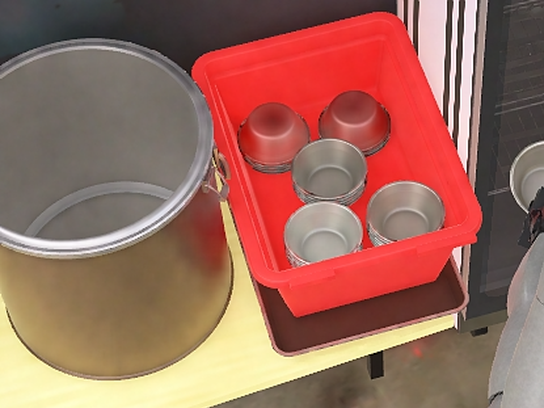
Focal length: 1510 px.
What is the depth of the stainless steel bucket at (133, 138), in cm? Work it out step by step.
Real size ≈ 63.0 cm
Edge pixels: (117, 40), (117, 380)
Size in the image = 380 − 40 = 340 px
Distance = focal length × real size / size in the image = 1510 × 63.0 / 340 = 279.8 cm
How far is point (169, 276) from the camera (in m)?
2.68
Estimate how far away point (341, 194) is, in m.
2.87
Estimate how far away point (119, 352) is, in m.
2.81
